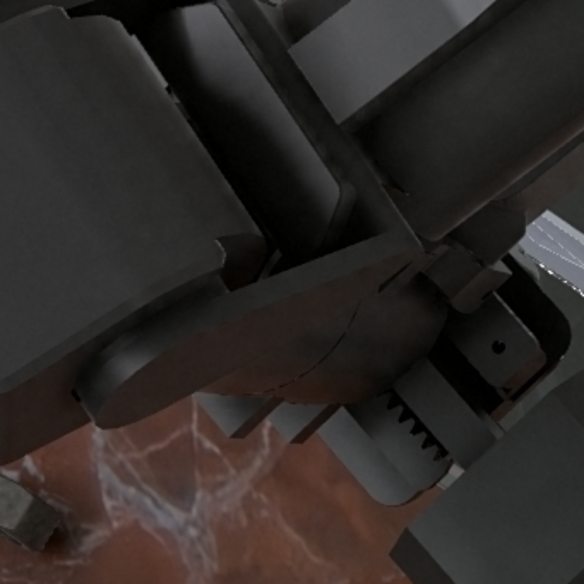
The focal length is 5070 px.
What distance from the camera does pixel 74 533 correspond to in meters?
1.254

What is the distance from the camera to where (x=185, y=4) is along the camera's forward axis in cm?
98.9

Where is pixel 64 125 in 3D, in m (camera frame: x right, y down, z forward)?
(-0.042, -0.031, 0.937)

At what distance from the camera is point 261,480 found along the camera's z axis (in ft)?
4.109

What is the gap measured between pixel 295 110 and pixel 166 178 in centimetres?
4.6

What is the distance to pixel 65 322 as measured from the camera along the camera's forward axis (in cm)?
92.6

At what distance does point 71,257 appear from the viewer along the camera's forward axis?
3.049 ft

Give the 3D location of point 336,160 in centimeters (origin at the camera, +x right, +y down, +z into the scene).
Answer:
(0.9, -2.5, 97.6)

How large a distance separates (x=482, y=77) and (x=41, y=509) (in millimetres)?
290

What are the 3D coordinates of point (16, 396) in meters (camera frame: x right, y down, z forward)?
(-0.051, 0.019, 0.931)

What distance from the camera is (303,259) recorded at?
0.972m

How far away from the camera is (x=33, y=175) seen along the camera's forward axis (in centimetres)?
93.4

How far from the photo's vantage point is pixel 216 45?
978 mm

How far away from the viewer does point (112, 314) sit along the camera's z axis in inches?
36.47
